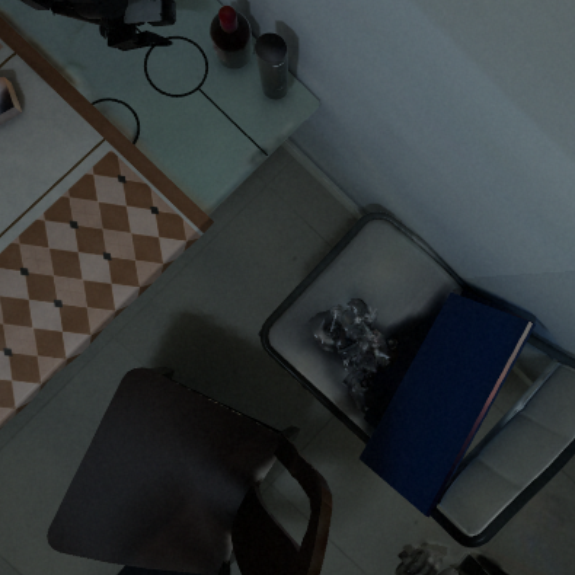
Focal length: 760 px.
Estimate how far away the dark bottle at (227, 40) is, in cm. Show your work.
Real size ≈ 6.9 cm
Endpoints: (212, 42), (251, 38)
Apparent size = √((251 − 212)² + (42 − 38)²) = 39 px
Depth = focal length × real size / apparent size = 760 × 6.9 / 39 = 134.5 cm
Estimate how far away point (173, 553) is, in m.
1.715
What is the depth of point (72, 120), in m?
1.441
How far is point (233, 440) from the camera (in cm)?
175.9
